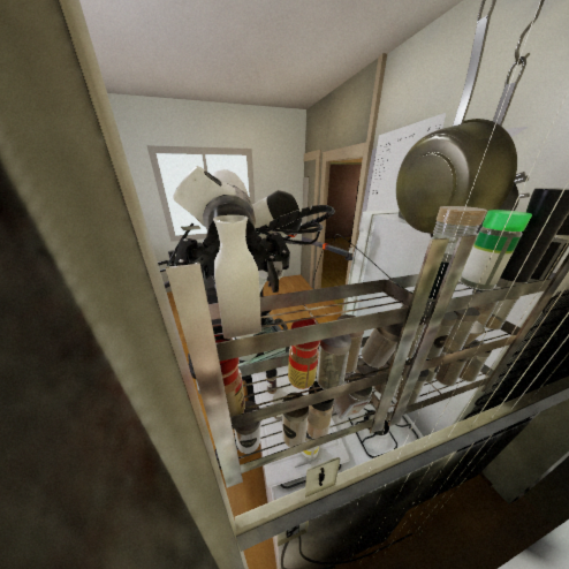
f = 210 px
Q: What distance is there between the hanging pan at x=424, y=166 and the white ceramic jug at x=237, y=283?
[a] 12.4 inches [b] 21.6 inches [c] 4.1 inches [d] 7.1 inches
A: b
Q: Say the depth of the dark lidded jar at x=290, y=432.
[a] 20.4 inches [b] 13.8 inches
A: b
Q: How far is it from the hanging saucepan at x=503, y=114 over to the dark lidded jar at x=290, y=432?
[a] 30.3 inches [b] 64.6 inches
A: a
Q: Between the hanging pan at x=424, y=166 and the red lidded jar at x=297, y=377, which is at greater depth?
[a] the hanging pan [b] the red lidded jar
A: a
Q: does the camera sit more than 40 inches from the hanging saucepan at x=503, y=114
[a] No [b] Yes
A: a
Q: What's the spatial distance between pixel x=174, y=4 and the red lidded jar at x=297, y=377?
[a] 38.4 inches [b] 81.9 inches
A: b
